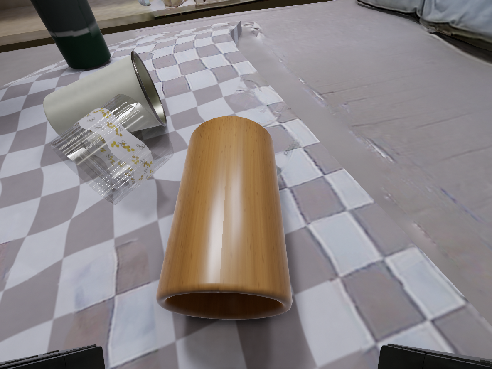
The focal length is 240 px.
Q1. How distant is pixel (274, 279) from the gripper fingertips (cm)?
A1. Looks like 4.0 cm.

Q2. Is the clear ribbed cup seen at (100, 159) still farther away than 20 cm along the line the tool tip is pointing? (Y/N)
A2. N

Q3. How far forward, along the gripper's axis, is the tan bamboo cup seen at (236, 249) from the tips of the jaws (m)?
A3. I'd say 0.038 m.

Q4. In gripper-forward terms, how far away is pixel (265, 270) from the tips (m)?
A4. Roughly 0.036 m.

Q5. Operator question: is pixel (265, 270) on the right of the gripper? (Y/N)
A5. Y

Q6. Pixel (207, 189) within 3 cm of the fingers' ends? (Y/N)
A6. N

